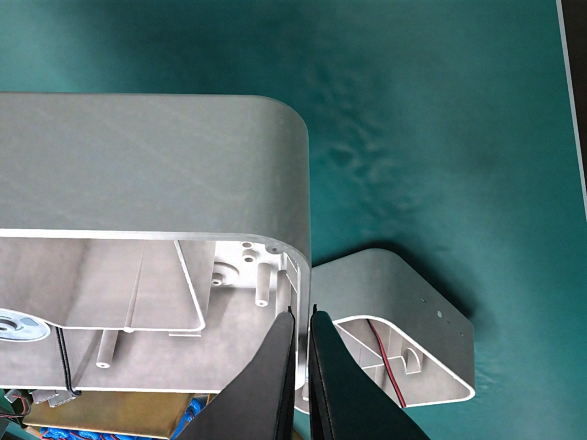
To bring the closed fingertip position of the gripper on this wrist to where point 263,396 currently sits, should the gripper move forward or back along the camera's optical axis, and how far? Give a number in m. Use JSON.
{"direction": "back", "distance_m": 0.052}

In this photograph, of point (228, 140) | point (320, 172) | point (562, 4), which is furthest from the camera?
point (562, 4)

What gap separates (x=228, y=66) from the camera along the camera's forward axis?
0.213 meters

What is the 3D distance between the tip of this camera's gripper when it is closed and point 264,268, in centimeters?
3.1

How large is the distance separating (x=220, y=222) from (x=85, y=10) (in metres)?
0.145

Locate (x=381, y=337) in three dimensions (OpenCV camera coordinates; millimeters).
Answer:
(45, 60, 282)

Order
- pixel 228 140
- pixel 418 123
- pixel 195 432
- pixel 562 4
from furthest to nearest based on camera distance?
1. pixel 562 4
2. pixel 418 123
3. pixel 228 140
4. pixel 195 432

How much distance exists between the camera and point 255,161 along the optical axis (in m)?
0.113

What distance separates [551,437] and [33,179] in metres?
0.440

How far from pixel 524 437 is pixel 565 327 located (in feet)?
0.584

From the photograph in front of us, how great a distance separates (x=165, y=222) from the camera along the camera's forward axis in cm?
10.3

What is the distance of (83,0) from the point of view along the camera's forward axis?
0.665 ft

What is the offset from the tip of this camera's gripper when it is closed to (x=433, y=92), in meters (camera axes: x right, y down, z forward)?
(0.049, -0.078, 0.044)

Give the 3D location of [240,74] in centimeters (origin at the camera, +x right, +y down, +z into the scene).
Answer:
(-2.1, -5.7, 21.4)

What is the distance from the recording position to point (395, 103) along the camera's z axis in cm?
21.0

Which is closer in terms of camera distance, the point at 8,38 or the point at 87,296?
the point at 87,296

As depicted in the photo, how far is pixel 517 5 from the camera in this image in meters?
0.171

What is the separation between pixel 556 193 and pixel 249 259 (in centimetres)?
13.5

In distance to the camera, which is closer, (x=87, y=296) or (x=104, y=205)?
(x=104, y=205)

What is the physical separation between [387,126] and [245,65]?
0.199 feet

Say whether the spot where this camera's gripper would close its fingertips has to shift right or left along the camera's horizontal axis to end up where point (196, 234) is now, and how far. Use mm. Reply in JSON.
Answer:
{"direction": "left", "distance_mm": 21}

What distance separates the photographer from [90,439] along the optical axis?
0.443m

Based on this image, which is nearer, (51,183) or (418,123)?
(51,183)

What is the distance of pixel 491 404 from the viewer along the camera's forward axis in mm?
400

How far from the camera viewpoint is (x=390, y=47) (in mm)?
192

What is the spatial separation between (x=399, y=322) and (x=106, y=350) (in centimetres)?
13.2

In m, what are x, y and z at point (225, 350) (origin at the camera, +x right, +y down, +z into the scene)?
(-0.023, 0.044, 0.186)
